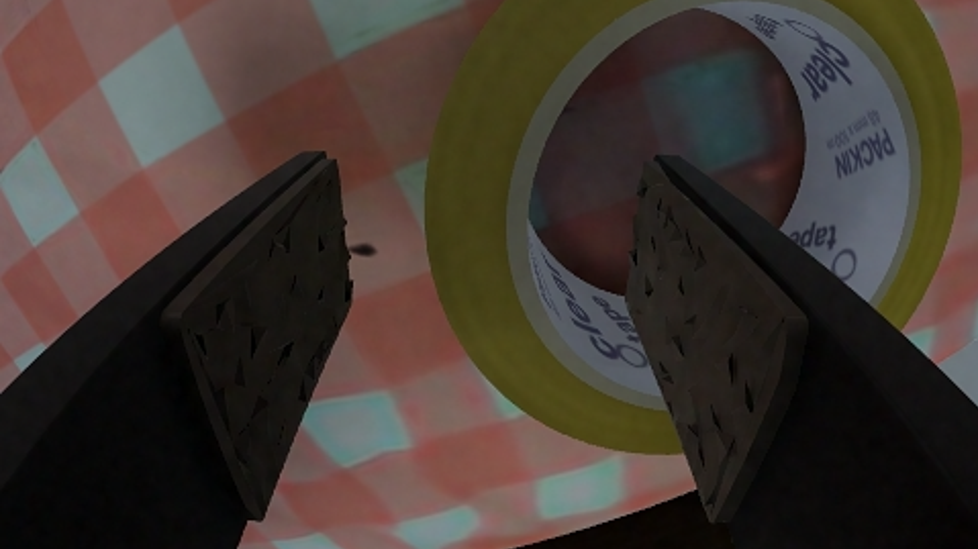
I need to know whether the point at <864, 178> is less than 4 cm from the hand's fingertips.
no
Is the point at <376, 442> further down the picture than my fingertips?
yes
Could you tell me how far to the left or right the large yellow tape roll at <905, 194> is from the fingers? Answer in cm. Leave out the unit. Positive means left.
-8.2
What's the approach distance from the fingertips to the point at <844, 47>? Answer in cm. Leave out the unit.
1.0
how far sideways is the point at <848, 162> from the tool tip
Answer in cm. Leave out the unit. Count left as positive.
-8.1
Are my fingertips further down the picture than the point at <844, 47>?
yes
